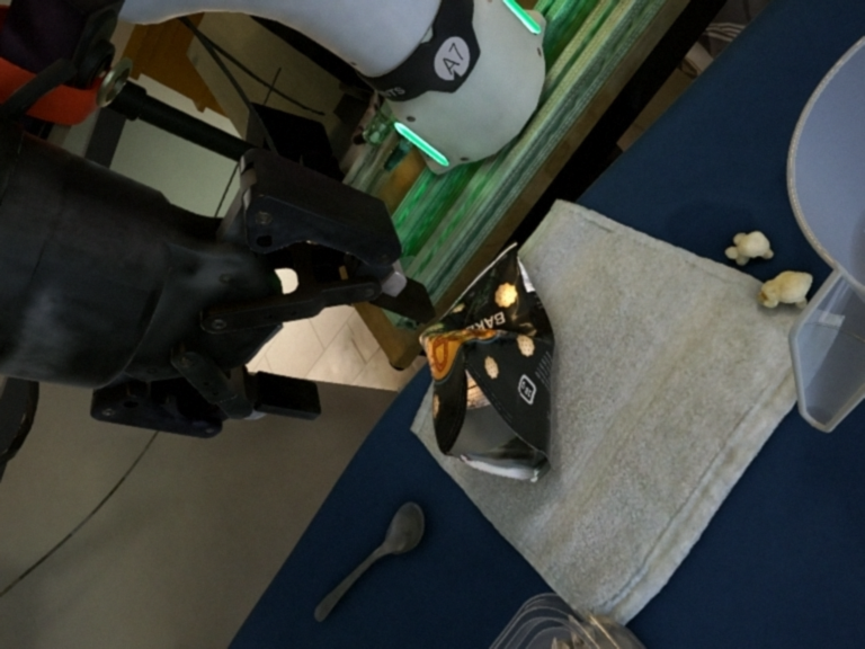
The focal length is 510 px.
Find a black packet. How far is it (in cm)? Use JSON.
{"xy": [483, 356], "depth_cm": 30.7}
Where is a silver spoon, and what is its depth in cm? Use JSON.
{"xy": [404, 538], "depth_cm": 43.2}
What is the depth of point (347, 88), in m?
0.77
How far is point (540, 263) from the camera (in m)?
0.40
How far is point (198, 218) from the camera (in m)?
0.18
